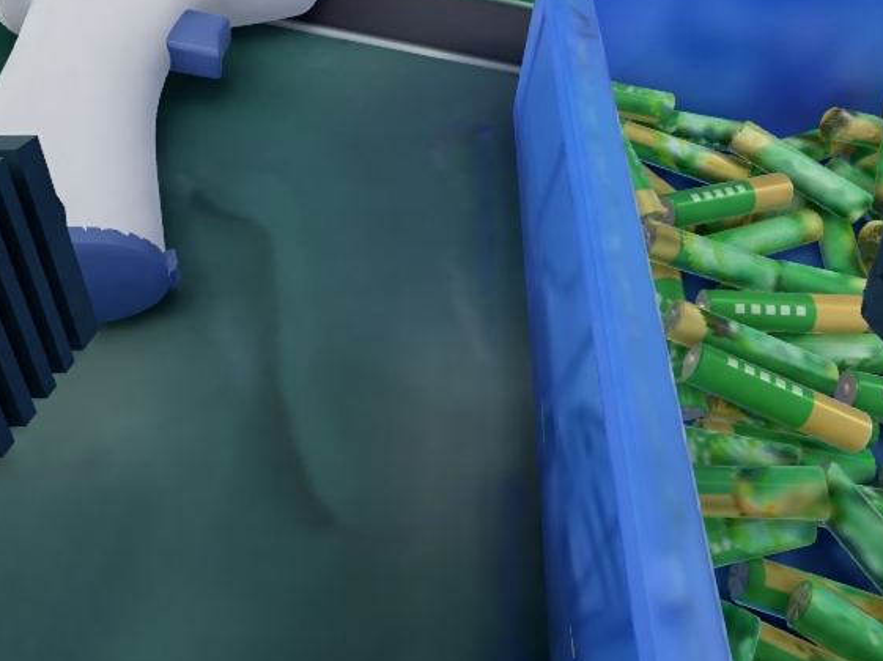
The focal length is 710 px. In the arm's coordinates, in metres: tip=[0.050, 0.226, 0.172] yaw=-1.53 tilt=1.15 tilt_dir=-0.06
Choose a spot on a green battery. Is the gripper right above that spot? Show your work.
Green battery: at (834, 612)
Where the gripper would land: (377, 498)
Offset right in the picture ~ 0.087 m
Offset up in the picture ~ -0.025 m
Picture right, in the arm's axes = (cos(yaw), sin(yaw)) = (cos(-1.53), sin(-1.53)) = (0.041, -0.999)
Picture up, in the arm's axes = (-sin(yaw), cos(yaw)) = (0.999, 0.041)
Move = offset right * picture right + offset up * picture up = 0.087 * (0.041, -0.999) + (-0.025) * (0.999, 0.041) = (-0.021, -0.088) m
New position = tip + move = (0.050, 0.226) + (-0.021, -0.088) = (0.029, 0.138) m
Distance to move = sqrt((-0.021)**2 + (-0.088)**2) = 0.090 m
Lined up (within 0.02 m)? 0.090 >= 0.02, so no
